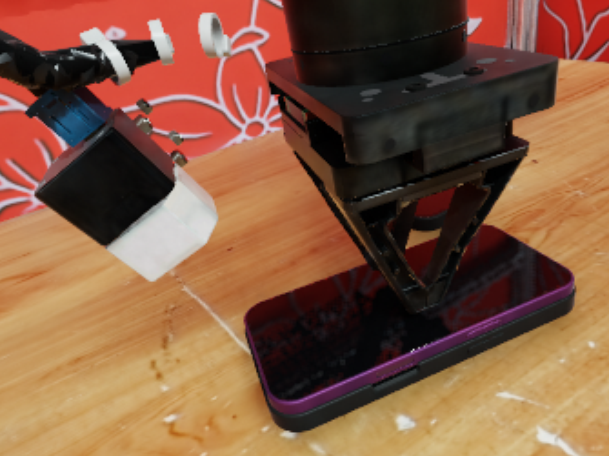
Operator: Which is further off, the black phone case at [422, 373] or pixel [380, 62]?
A: pixel [380, 62] B: the black phone case at [422, 373]
Robot: B
Operator: Based on this photo, what's the distance between pixel [280, 208] and the black phone case at [422, 373]?
A: 20.0 cm B: 37.2 cm
Robot: A
Operator: Could you estimate how far pixel [455, 429] is from the camera?
A: 7.7 cm B: 16.6 cm C: 35.7 cm D: 3.6 cm
Robot: B
